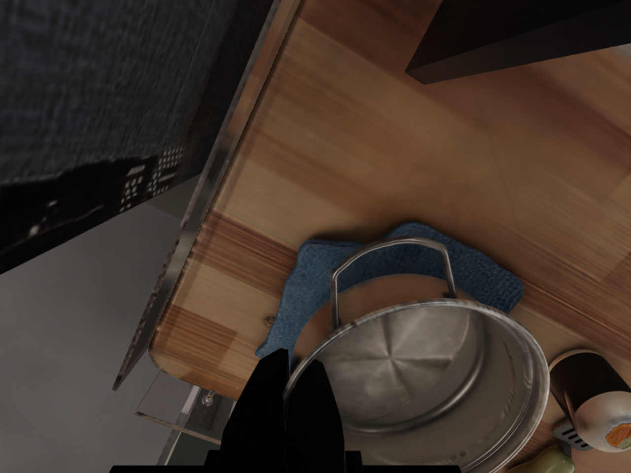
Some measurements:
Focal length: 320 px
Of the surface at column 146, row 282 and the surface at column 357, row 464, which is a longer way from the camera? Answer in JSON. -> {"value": "surface at column 146, row 282"}
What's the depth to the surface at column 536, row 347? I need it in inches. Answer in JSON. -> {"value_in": 4.0}
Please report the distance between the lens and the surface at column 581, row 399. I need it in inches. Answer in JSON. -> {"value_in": 6.1}
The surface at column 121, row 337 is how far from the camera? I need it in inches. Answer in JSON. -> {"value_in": 32.0}
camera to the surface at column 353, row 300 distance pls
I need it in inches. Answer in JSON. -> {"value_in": 4.3}
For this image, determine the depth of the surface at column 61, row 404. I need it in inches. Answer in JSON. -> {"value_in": 35.5}
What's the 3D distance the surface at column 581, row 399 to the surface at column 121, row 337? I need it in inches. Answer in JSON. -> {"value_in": 36.5}
